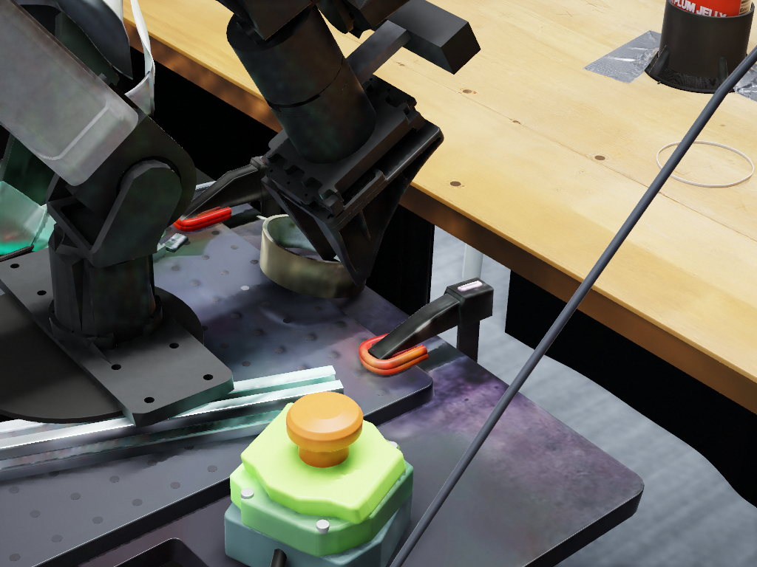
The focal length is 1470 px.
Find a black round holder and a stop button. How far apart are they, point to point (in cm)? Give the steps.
Black round holder: pixel (671, 55), depth ≈ 133.8 cm
Stop button: pixel (360, 480), depth ≈ 78.6 cm
Gap across the image ≈ 41.8 cm
Depth gap = 133.8 - 78.6 = 55.2 cm
Straight-line distance = sqrt(gap across the image^2 + depth gap^2) = sqrt(41.8^2 + 55.2^2) = 69.2 cm
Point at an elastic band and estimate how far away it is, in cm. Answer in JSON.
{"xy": [711, 143], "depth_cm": 123.7}
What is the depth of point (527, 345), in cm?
248.5
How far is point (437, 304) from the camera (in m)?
0.970
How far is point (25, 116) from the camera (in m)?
0.803
